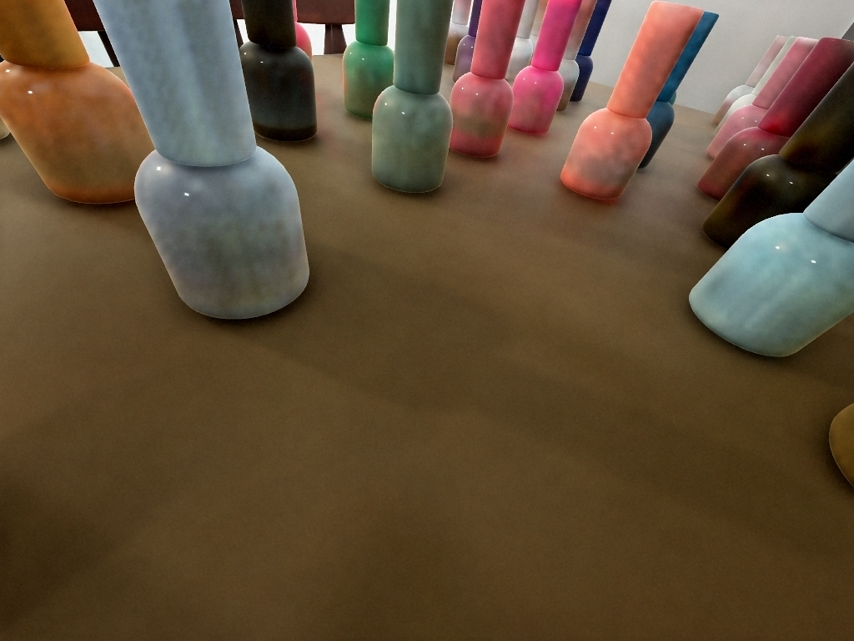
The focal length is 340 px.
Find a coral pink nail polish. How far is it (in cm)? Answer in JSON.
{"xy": [611, 146], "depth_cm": 14.0}
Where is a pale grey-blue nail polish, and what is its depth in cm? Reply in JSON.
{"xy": [233, 213], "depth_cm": 6.1}
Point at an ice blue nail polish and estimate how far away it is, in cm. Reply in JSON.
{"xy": [796, 275], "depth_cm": 8.0}
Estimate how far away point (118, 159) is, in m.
0.10
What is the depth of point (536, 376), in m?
0.08
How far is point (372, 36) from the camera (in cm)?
17.0
